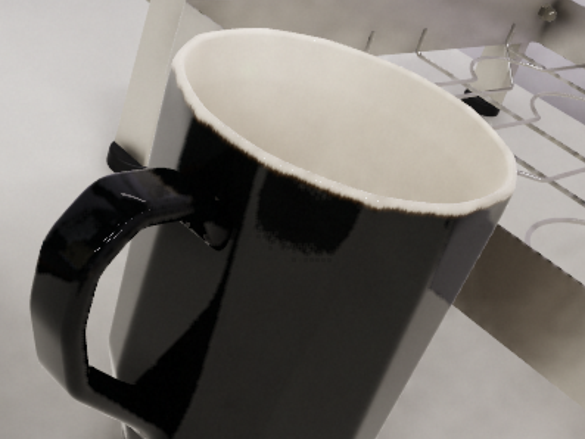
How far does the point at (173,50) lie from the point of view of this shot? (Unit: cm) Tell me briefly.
37.0 cm from the camera.
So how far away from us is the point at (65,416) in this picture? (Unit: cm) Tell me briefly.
Roughly 28.4 cm.
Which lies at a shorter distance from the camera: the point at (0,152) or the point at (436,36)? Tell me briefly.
The point at (0,152).
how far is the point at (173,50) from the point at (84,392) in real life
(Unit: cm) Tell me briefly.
18.9 cm or so.
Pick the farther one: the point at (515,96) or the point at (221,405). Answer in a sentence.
I think the point at (515,96).
